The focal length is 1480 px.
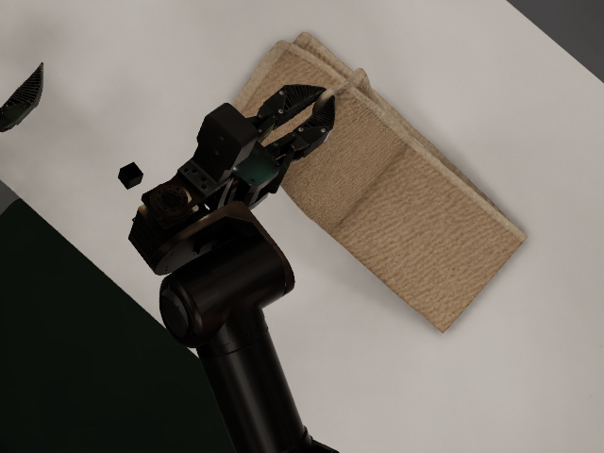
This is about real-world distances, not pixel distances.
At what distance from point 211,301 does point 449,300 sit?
505 mm

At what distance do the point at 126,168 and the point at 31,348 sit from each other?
0.968 meters

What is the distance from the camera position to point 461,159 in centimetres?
186.7

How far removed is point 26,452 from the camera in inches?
94.10

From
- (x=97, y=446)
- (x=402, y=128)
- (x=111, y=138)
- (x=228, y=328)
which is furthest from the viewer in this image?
(x=97, y=446)

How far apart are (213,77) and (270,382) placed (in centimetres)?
56.1

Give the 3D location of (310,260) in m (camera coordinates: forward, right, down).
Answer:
(1.881, 0.010, 0.043)

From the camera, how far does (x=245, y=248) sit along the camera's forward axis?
4.774ft

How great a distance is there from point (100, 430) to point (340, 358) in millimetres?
648

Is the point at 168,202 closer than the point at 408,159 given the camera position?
Yes

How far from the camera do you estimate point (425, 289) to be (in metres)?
1.835

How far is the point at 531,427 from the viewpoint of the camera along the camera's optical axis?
185.1 centimetres

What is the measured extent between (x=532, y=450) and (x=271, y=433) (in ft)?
1.642

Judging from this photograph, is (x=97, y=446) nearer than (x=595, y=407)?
No

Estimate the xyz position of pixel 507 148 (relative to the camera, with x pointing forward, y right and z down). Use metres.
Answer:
(1.862, 0.258, -0.098)

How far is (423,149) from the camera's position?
1.807 m

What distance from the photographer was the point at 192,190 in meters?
1.461

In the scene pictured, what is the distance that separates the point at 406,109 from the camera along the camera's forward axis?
187.5 cm

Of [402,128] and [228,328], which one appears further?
[402,128]

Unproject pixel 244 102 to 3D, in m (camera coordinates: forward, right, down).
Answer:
(1.872, -0.072, -0.157)

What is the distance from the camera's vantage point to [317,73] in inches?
73.86

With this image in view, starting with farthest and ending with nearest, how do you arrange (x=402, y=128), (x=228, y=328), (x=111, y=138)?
(x=111, y=138) → (x=402, y=128) → (x=228, y=328)

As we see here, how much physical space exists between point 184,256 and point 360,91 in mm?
313
